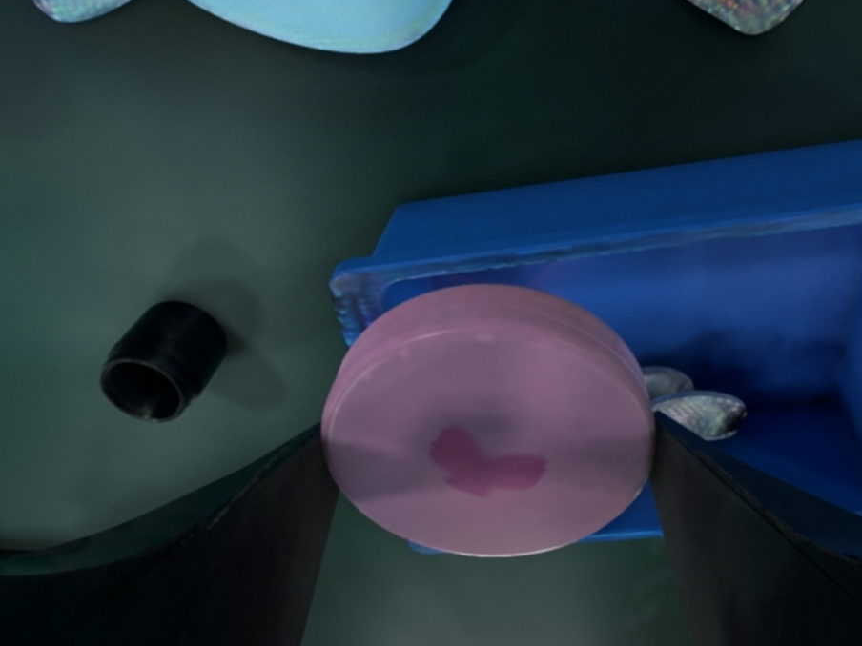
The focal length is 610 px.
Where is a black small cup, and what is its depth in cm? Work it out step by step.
Position in the image: (167, 354)
Opposite edges: (128, 329), (200, 395)
Apparent size = sqrt((200 - 128)^2 + (395 - 329)^2) = 98 px
True size: about 3.8 cm
Distance from the camera = focal length * true size / apparent size = 610 * 3.8 / 98 = 23.7 cm
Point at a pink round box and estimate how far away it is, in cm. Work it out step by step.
Position in the image: (412, 425)
Opposite edges: (322, 420), (653, 420)
Apparent size = 653 - 322 = 331 px
True size: about 7.0 cm
Distance from the camera = focal length * true size / apparent size = 610 * 7.0 / 331 = 12.9 cm
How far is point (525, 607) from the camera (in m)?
0.370
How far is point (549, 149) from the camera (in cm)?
21.1
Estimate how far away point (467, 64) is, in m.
0.197
